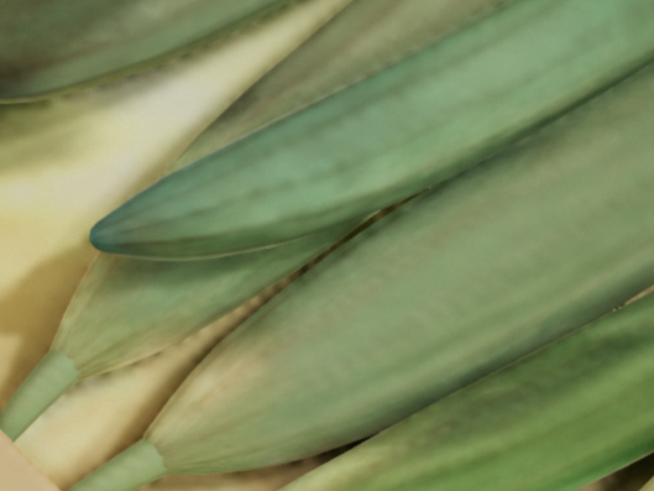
Question: If you measured straight from point [598, 157] to point [267, 215] with a ruler, what would you get? Give it in centimeters. Leave out the unit.
Answer: 9

Question: depth of point [430, 465]
Give it in centimeters. Leave out the unit.
Answer: 69

Question: how far away is point [9, 480] from point [430, 465]
Give it in centimeters. Leave out the unit.
Answer: 10

Question: distance from point [425, 50] to point [280, 476]? Give it in centimeters. Leave out the unit.
Answer: 11

Question: what depth is point [598, 157] at
Give it in centimeters. Leave out the unit.
Answer: 72

Question: How much distance separates the camera from point [280, 476]? Give it in centimeters. Leave out the unit.
Answer: 72

